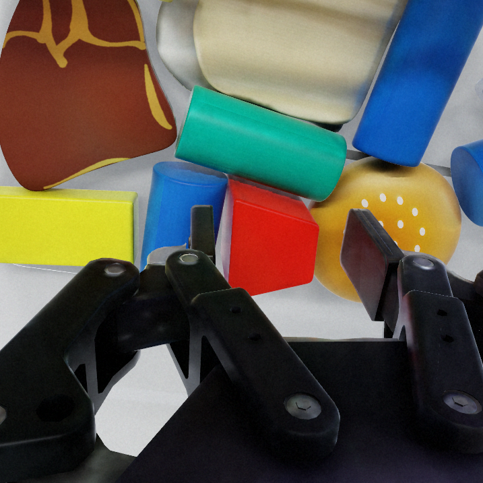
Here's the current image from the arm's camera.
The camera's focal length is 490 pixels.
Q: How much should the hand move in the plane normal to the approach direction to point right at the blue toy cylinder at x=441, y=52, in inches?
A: Right: 2.2 inches, up: 2.3 inches
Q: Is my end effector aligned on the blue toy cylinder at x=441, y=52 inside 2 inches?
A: No
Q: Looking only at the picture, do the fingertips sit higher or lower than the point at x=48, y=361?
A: Higher
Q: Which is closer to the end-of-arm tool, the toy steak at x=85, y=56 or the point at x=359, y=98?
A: The point at x=359, y=98
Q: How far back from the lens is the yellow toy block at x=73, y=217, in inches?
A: 7.6 inches
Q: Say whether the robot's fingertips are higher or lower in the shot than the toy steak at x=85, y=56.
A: Lower
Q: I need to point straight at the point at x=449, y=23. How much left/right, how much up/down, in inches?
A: Right: 2.3 inches, up: 2.7 inches
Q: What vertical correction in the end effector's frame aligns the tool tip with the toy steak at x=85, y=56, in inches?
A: Up: 2.2 inches
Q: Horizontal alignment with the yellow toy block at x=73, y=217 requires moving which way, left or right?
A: Left
